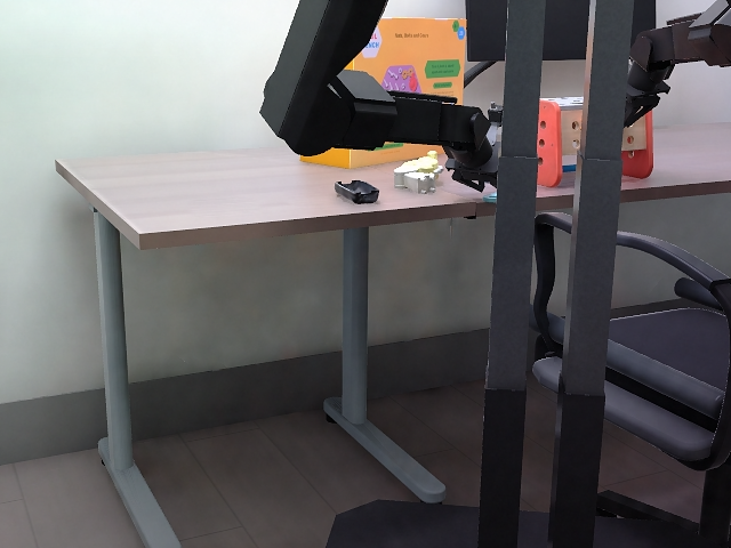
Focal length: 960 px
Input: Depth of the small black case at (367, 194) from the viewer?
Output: roughly 1.64 meters
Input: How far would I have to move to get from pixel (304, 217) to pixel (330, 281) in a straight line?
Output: roughly 0.98 meters
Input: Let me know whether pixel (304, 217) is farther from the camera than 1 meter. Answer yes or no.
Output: yes
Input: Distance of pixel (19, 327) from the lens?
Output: roughly 2.19 meters
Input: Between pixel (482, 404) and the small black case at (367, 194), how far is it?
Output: roughly 1.14 meters
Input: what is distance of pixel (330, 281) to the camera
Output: roughly 2.51 meters
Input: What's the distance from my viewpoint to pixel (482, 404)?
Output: roughly 2.62 meters
